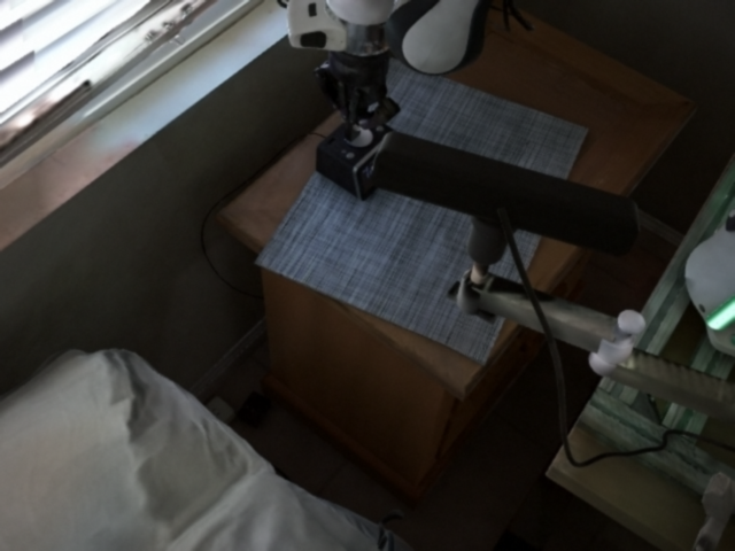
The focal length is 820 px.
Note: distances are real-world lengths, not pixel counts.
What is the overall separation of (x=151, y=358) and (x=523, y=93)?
75.7 cm

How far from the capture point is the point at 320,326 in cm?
125.8

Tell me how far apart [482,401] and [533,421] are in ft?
0.794

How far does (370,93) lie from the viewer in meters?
1.009

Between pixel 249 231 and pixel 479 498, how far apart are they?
30.52 inches

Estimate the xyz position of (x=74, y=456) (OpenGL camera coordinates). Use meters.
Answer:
(-0.325, -0.200, -0.905)

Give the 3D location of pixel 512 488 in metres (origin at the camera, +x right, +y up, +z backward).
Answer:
(0.283, -0.416, -1.596)

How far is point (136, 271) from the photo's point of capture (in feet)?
3.952

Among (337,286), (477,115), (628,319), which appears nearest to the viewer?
(628,319)

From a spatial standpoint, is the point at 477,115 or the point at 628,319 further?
the point at 477,115

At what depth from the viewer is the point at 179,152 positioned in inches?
44.19

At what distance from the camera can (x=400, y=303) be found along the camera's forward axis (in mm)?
1064

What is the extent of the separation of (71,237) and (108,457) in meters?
0.297

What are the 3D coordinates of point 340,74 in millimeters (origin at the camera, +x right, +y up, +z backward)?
(-32, 242, -981)

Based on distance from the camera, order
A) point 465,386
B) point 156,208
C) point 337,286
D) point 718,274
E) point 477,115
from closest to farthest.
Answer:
point 718,274, point 465,386, point 337,286, point 156,208, point 477,115

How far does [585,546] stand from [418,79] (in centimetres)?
92.0

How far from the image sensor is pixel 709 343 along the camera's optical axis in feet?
2.944

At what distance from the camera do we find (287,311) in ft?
4.280

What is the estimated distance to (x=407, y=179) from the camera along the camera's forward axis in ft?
1.728

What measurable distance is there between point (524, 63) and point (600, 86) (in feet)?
0.413

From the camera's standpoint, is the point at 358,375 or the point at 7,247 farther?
the point at 358,375

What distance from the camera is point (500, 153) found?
3.987 ft

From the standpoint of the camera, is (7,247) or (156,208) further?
(156,208)
